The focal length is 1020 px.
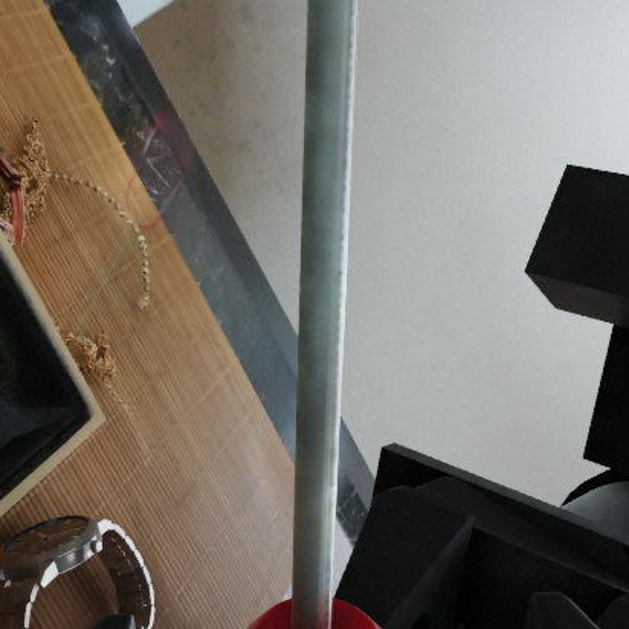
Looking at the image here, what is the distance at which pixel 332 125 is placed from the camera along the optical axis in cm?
10.0

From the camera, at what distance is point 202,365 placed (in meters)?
0.498

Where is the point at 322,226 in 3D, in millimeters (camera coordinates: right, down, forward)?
(1, -9, 104)

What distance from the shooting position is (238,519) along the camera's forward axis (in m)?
0.480

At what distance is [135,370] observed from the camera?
45.0cm

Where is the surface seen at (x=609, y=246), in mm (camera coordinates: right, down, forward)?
(56, -13, 197)

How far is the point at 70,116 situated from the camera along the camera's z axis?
0.473 meters

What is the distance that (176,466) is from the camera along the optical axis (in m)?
0.452

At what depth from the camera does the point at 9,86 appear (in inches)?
17.33

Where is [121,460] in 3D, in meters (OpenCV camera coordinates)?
(-0.081, 0.060, 0.421)

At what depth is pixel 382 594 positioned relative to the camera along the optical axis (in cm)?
18.1

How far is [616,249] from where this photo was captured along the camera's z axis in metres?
0.196
